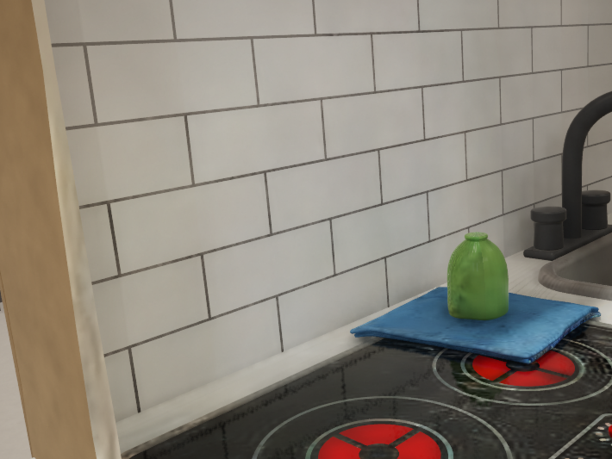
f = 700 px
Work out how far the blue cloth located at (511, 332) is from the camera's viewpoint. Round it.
About 0.40 metres from the camera.
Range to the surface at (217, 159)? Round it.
Looks like 0.38 metres.
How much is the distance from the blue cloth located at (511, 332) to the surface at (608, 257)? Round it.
I get 0.23 metres.
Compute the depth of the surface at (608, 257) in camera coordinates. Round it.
Roughly 0.58 metres from the viewpoint.
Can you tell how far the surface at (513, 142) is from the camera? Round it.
0.57 metres from the camera.
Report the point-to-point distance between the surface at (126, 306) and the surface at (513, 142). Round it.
Around 0.36 metres, point to point.
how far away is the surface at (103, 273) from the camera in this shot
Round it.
0.34 metres, roughly.
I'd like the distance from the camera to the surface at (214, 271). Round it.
The depth is 0.38 metres.
